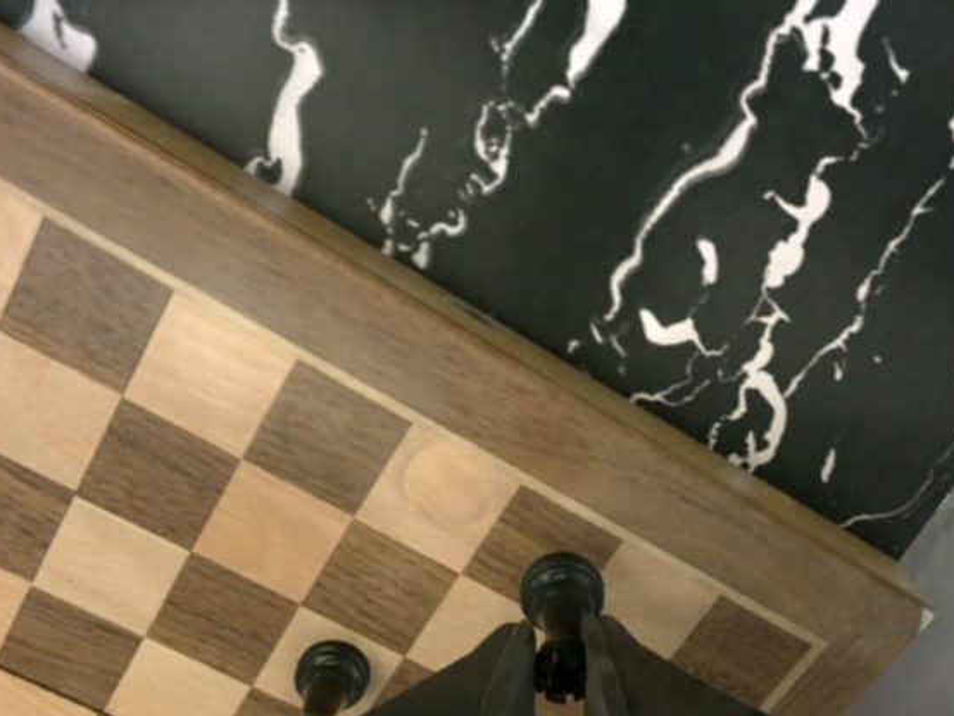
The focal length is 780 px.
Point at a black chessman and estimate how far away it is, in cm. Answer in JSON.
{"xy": [566, 592], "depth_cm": 15.4}
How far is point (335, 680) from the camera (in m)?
0.195
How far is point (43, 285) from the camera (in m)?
0.173
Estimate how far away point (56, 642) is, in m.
0.202
